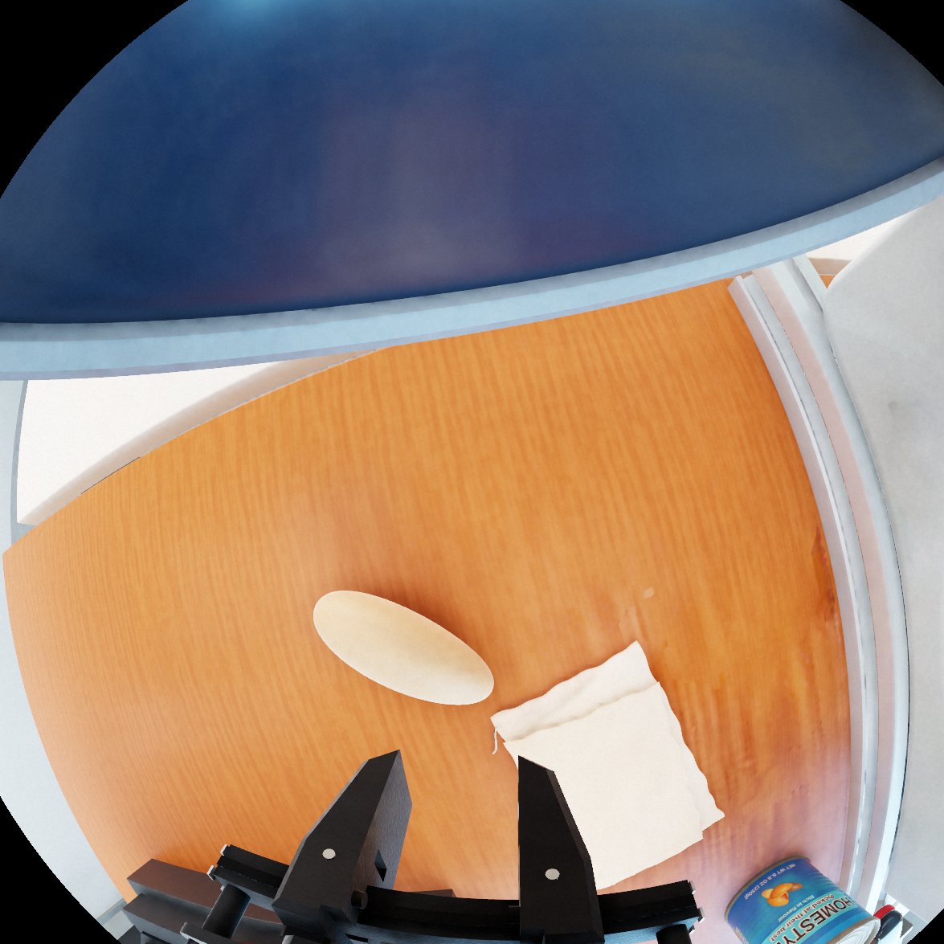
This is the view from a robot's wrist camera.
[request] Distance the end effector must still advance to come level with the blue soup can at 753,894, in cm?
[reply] 1.0 cm.
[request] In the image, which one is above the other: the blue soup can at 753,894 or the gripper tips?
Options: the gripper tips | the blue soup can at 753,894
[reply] the gripper tips
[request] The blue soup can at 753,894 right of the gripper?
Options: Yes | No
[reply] Yes
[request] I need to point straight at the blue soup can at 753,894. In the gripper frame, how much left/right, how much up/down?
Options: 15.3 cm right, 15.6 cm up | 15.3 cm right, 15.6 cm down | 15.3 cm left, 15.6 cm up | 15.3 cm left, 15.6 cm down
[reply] 15.3 cm right, 15.6 cm down
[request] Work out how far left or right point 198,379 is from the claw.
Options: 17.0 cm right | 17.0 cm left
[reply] 17.0 cm left
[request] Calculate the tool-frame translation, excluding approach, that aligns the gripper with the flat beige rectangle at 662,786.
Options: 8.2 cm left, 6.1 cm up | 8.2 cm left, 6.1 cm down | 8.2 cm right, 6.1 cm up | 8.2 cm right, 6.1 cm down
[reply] 8.2 cm right, 6.1 cm down
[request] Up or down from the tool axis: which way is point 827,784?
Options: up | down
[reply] down
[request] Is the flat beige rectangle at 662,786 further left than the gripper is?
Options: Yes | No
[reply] No
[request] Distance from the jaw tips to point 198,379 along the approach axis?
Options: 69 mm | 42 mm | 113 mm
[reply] 113 mm
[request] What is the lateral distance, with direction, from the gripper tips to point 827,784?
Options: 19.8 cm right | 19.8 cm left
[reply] 19.8 cm right
